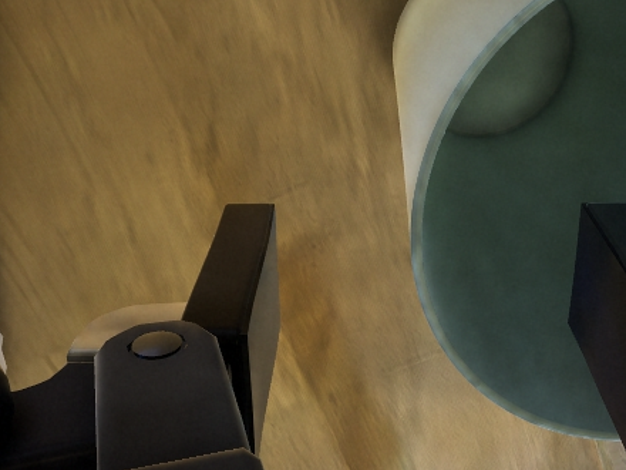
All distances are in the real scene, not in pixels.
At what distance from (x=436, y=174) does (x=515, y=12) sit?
0.10m

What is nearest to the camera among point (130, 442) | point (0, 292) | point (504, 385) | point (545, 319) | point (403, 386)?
point (130, 442)

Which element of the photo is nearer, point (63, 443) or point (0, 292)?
point (63, 443)

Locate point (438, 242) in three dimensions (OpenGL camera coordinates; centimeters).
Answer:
(2.6, -0.2, -17.8)

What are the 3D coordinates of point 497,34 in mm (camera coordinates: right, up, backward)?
(27, 29, -121)

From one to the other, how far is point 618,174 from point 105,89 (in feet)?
0.48

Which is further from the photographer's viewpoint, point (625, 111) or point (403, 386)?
point (403, 386)

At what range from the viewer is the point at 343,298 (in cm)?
28.5

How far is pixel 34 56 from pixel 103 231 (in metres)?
0.06

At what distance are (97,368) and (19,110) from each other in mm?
190

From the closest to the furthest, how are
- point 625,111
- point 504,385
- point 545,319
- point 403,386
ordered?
1. point 504,385
2. point 545,319
3. point 625,111
4. point 403,386

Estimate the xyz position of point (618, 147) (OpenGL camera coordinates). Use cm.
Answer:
(8.1, 2.3, -22.1)

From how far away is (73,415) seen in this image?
8.2 cm

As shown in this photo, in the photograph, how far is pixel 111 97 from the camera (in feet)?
0.83

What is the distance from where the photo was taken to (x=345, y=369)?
0.30 meters

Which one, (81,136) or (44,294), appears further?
(44,294)

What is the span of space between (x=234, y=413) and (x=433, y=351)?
230 millimetres

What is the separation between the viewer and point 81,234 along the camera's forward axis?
26.9 cm

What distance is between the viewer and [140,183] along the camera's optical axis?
0.26 metres

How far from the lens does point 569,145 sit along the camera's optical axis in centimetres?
23.8

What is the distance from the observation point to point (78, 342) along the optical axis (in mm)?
93

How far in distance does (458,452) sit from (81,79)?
187mm

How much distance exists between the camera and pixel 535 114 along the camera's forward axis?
0.26 metres
